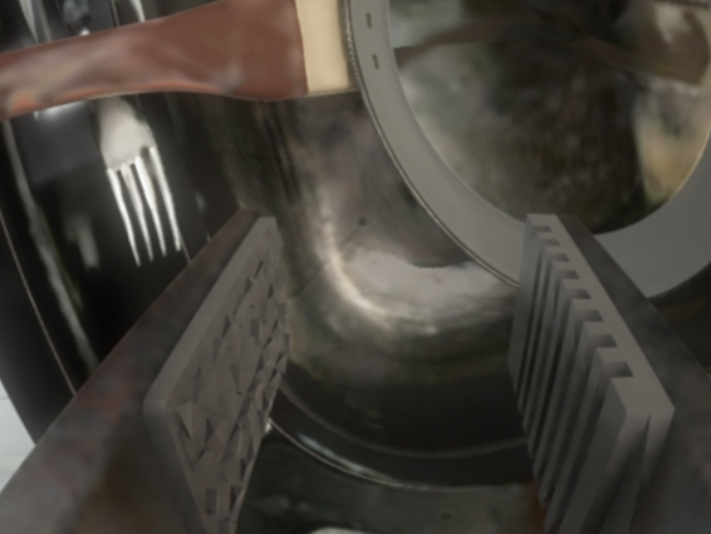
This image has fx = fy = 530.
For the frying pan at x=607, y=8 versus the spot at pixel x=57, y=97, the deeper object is the frying pan at x=607, y=8.
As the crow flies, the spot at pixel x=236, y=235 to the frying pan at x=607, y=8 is 270mm.
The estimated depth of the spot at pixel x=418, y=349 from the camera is 334mm.
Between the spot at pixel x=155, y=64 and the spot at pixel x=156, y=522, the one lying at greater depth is the spot at pixel x=155, y=64.
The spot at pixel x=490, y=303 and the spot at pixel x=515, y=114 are 136mm apart.
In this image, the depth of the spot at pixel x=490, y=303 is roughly 336mm.
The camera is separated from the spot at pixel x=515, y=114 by 242mm.
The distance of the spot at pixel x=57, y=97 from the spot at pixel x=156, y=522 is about 148mm.
